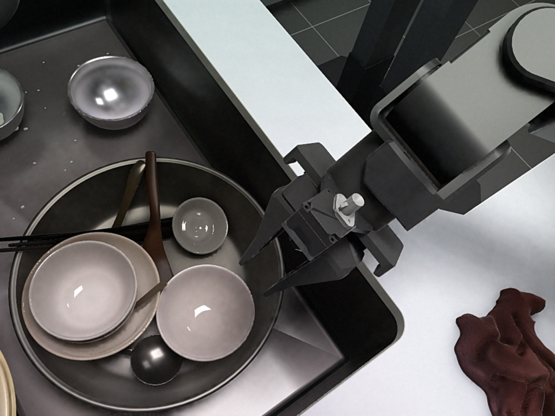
Any idea how wide the small grey dish at <206, 226> is?

75 millimeters

Is the bowl at <123, 84> small enough across to fit a 200 millimeters opening?

yes

As seen in the photo, which lies farther from the camera: the small grey dish at <206, 226> or the white bowl at <67, 299>?

the small grey dish

